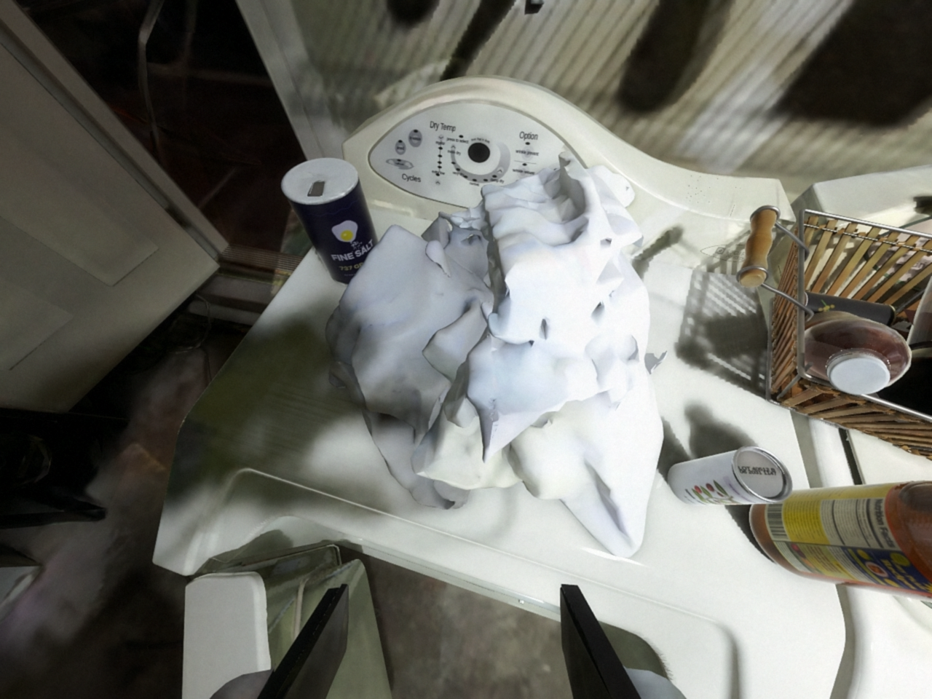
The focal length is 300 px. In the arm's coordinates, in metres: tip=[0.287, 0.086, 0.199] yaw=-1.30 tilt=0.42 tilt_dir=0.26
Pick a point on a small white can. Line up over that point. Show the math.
Small white can: pixel (713, 481)
Going straight down, the gripper lands at: (461, 542)
Gap right in the picture ≈ 0.216 m
Gap up in the picture ≈ 0.050 m
Picture right, in the arm's axes = (cos(yaw), sin(yaw)) = (cos(-1.30), sin(-1.30)) = (0.267, -0.964)
Picture up, in the arm's axes = (-sin(yaw), cos(yaw)) = (0.964, 0.267)
Move = gap right × picture right + gap up × picture up = 0.216 × (0.267, -0.964) + 0.050 × (0.964, 0.267) = (0.106, -0.195) m
Target = tip + move = (0.287, 0.086) + (0.106, -0.195) = (0.393, -0.109) m
Distance to move = √(0.106² + (-0.195)²) = 0.222 m
Lined up before the move (within 0.02 m)? 0.222 ≥ 0.02, so no
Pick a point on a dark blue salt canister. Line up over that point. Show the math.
Dark blue salt canister: pixel (315, 191)
Going straight down, the gripper lands at: (461, 542)
Gap right in the picture ≈ -0.162 m
Gap up in the picture ≈ 0.336 m
Picture right, in the arm's axes = (cos(yaw), sin(yaw)) = (cos(-1.30), sin(-1.30)) = (0.267, -0.964)
Picture up, in the arm's axes = (-sin(yaw), cos(yaw)) = (0.964, 0.267)
Move = gap right × picture right + gap up × picture up = -0.162 × (0.267, -0.964) + 0.336 × (0.964, 0.267) = (0.281, 0.246) m
Target = tip + move = (0.287, 0.086) + (0.281, 0.246) = (0.568, 0.332) m
Distance to move = √(0.281² + 0.246²) = 0.373 m
Lined up before the move (within 0.02 m)? 0.373 ≥ 0.02, so no
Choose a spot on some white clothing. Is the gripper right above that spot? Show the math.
White clothing: pixel (595, 425)
Going straight down, the gripper lands at: (461, 542)
Gap right in the picture ≈ 0.120 m
Gap up in the picture ≈ 0.095 m
Picture right, in the arm's axes = (cos(yaw), sin(yaw)) = (cos(-1.30), sin(-1.30)) = (0.267, -0.964)
Picture up, in the arm's axes = (-sin(yaw), cos(yaw)) = (0.964, 0.267)
Move = gap right × picture right + gap up × picture up = 0.120 × (0.267, -0.964) + 0.095 × (0.964, 0.267) = (0.124, -0.090) m
Target = tip + move = (0.287, 0.086) + (0.124, -0.090) = (0.411, -0.004) m
Distance to move = √(0.124² + (-0.090)²) = 0.153 m
Lined up (within 0.02 m)? 0.153 ≥ 0.02, so no
